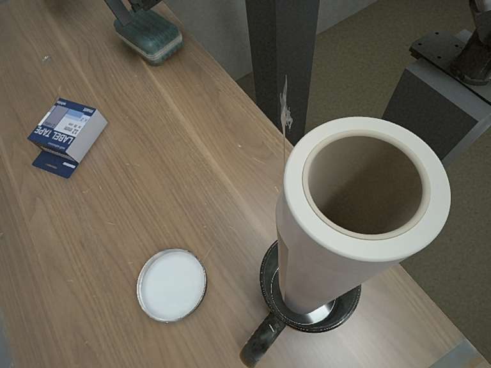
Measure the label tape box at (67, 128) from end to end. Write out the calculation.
True span: about 12.4 cm
Endpoints: (40, 168), (84, 105)
Span in pixels = sqrt((84 - 40)^2 + (168 - 105)^2) = 77 px
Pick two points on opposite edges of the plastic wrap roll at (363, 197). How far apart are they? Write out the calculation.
True span: about 4.5 cm
Endpoints: (280, 194), (450, 201)
Span in pixels = sqrt((450 - 280)^2 + (201 - 194)^2) = 170 px
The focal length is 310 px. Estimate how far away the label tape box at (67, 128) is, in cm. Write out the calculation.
Depth = focal length * true span / span in pixels = 310 * 12.4 / 77 = 49.9 cm
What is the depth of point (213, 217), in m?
0.427
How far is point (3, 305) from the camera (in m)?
0.405
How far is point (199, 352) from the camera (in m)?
0.356
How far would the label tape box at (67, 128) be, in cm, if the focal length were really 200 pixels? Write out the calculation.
Depth = focal length * true span / span in pixels = 200 * 12.4 / 77 = 32.2 cm
